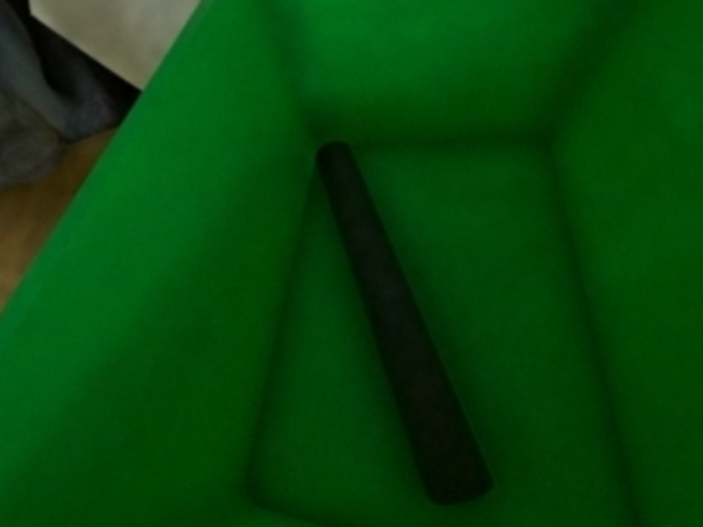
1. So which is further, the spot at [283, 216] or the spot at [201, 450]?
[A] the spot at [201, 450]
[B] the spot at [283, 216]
B
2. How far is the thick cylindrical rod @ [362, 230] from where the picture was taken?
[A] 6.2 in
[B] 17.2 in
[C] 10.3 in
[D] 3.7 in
D
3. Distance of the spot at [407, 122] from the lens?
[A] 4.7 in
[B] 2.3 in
A
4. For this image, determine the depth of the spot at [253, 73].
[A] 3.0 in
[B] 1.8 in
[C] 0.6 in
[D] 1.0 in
A
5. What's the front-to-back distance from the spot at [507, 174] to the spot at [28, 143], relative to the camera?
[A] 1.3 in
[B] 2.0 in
A
